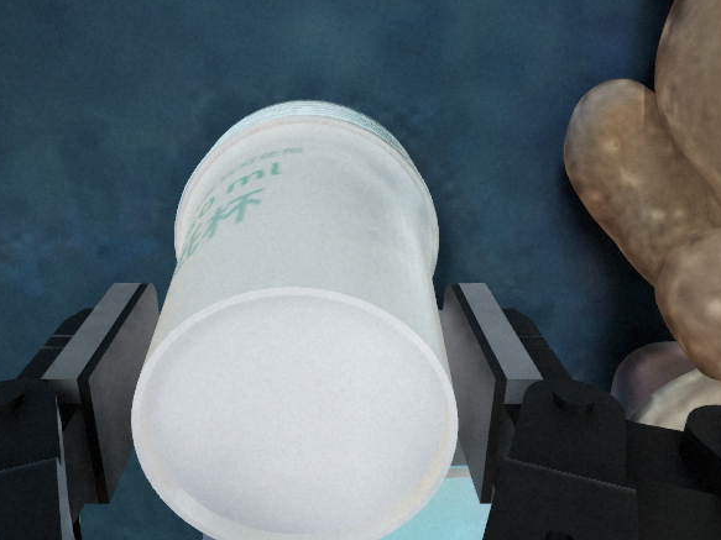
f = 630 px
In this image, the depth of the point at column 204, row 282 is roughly 96 mm.
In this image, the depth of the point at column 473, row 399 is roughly 101 mm.
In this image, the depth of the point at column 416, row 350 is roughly 97 mm.
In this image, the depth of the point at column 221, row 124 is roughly 202 mm.
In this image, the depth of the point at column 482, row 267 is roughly 227 mm.
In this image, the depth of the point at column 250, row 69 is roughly 197 mm.
